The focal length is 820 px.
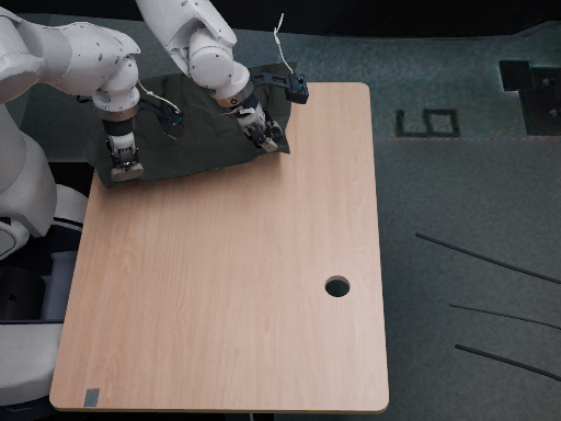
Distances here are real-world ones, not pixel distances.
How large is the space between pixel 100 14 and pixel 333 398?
1.922 meters

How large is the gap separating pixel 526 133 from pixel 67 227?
145.5 centimetres

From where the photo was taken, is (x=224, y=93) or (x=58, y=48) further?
(x=224, y=93)

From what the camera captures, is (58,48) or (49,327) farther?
(49,327)

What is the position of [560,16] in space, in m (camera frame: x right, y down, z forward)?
(0.960, -0.663, 2.803)

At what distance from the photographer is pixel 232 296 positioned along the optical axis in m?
1.555

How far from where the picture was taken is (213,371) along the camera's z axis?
1464mm

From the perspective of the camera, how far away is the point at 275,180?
1.721 m

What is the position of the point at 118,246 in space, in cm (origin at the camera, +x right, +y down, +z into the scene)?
(-32.2, 7.1, 163.0)

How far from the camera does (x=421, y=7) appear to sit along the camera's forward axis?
2.692 metres

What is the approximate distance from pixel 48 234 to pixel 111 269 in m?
0.498

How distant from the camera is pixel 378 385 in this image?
1440 mm

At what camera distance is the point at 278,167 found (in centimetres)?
174.2

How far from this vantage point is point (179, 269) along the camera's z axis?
62.78 inches

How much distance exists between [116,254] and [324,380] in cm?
48.7

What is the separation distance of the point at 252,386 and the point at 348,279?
28.5 centimetres

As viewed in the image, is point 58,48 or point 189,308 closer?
point 58,48

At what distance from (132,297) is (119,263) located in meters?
0.084

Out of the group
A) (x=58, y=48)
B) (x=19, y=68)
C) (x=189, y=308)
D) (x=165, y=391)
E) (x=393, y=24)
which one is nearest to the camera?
(x=19, y=68)

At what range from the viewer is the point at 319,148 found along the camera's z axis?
5.809 feet

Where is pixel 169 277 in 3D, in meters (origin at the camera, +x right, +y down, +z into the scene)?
(-0.215, 0.131, 1.583)

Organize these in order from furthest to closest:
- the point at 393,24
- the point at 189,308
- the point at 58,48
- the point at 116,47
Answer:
the point at 393,24 → the point at 189,308 → the point at 116,47 → the point at 58,48

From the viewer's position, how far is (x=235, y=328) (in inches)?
59.62
